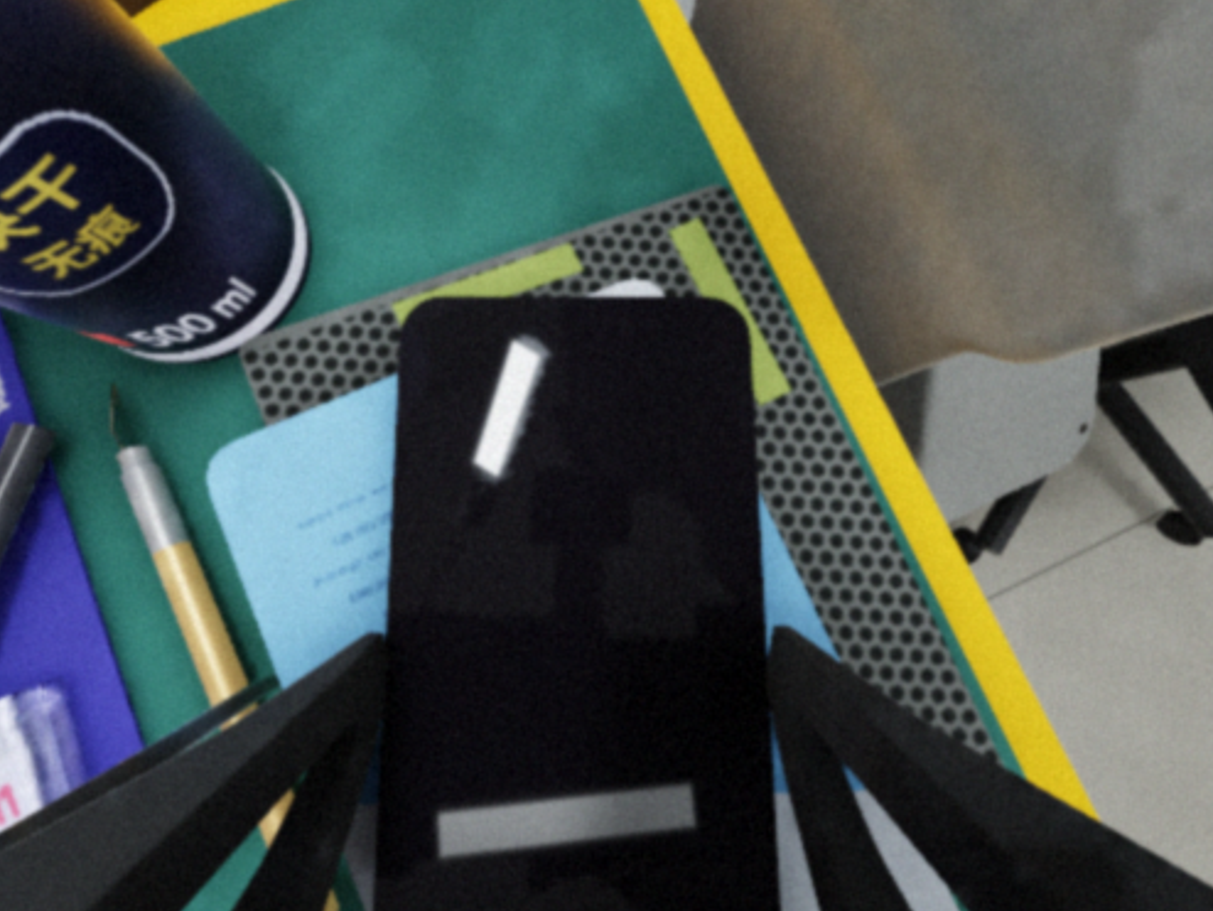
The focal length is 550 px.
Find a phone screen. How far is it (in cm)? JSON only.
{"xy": [622, 531], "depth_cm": 11.1}
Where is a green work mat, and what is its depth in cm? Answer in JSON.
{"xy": [558, 124], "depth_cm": 16.5}
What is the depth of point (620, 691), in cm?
10.7
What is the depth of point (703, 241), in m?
0.156
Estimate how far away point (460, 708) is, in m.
0.105
